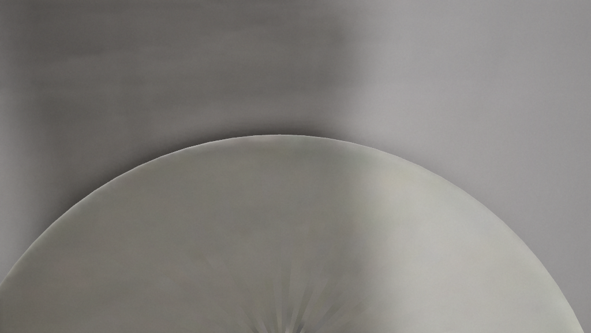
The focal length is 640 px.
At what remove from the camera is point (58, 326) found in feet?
0.211

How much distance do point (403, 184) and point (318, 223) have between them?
0.039ft

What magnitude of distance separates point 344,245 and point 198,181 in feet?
0.063

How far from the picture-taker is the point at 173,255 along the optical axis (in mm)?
70

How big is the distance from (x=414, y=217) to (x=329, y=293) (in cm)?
1.4

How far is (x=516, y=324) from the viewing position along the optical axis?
0.216 feet

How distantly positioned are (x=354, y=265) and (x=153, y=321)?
0.022 metres

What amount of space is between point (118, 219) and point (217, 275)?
14 mm

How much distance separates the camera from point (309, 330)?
0.213 ft

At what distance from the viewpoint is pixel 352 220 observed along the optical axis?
7.4 cm

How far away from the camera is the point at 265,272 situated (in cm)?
6.9

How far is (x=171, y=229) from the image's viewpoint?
0.238 feet

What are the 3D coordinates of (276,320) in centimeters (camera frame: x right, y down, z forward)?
(-0.2, 1.6, 6.5)

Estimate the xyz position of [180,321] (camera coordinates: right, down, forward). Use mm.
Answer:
(-12, 16, 65)

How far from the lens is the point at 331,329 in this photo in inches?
2.56

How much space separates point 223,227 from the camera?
0.073 metres

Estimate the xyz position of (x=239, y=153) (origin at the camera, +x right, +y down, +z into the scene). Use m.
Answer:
(-0.007, -0.002, 0.080)
